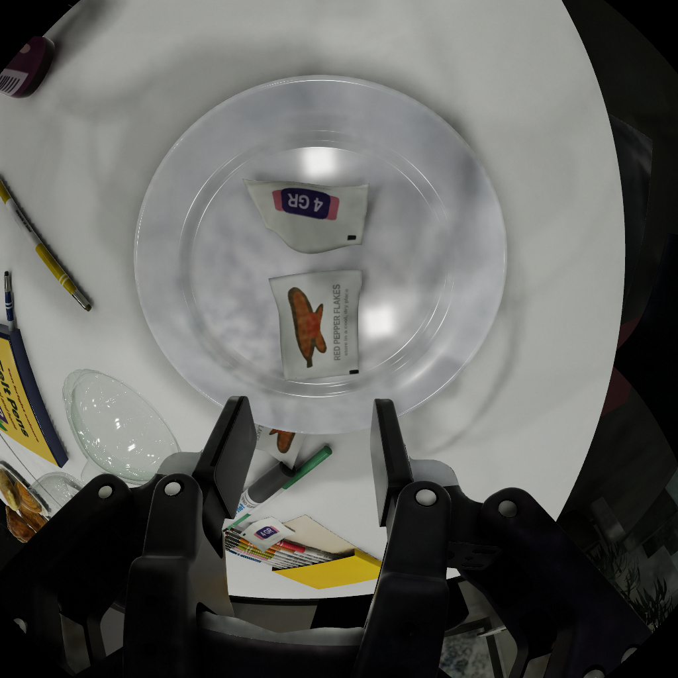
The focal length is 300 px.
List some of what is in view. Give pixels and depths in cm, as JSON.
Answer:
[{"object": "white plate", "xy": [443, 220], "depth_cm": 12.3}, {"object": "pepper packet", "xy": [315, 349], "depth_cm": 15.2}]

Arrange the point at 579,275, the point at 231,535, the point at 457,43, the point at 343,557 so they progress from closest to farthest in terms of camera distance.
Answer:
the point at 457,43 < the point at 579,275 < the point at 231,535 < the point at 343,557

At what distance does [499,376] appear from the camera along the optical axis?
0.547ft

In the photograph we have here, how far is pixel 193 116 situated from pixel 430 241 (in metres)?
0.132

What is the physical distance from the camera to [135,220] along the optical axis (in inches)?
4.87

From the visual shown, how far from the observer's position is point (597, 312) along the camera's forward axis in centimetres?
14.7

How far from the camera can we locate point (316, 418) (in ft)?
0.544

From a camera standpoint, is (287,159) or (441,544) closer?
(441,544)

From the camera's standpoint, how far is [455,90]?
3.87 inches

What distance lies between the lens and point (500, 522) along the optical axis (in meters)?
0.047

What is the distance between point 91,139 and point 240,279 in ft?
0.434

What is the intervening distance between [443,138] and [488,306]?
83 mm

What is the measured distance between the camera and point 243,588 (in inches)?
14.03

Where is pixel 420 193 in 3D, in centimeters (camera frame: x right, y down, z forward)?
(3.7, -6.6, 12.0)

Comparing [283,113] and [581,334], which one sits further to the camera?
[581,334]

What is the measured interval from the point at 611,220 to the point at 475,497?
24.8 centimetres

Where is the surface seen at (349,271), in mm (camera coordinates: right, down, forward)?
(5, -31, 134)

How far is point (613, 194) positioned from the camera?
112 millimetres
